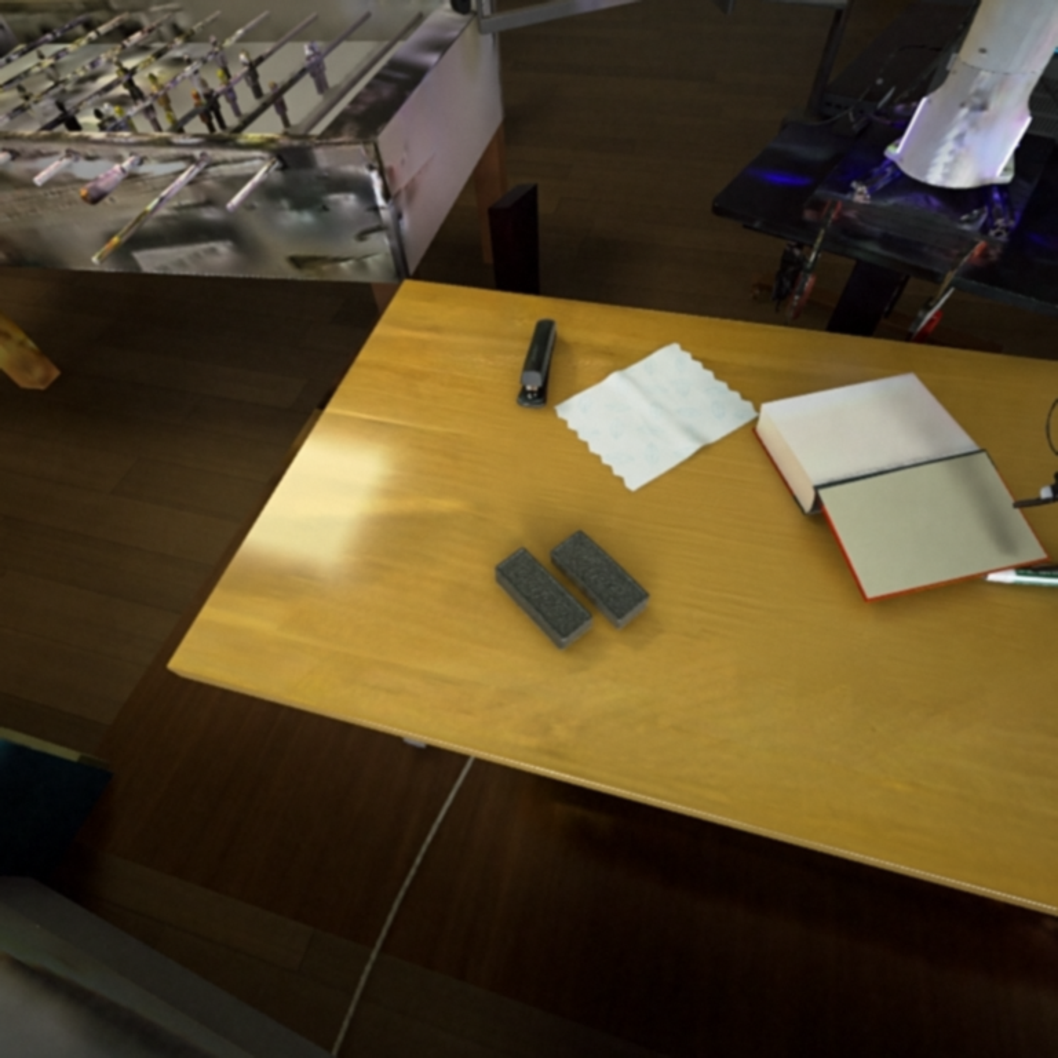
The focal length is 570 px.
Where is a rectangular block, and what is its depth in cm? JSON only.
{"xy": [557, 608], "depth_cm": 65.5}
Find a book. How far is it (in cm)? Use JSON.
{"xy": [941, 525], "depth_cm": 68.7}
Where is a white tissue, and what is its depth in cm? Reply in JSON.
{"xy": [682, 402], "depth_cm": 85.6}
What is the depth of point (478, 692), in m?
0.64
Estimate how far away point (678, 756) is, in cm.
59.0
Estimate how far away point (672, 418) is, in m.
0.84
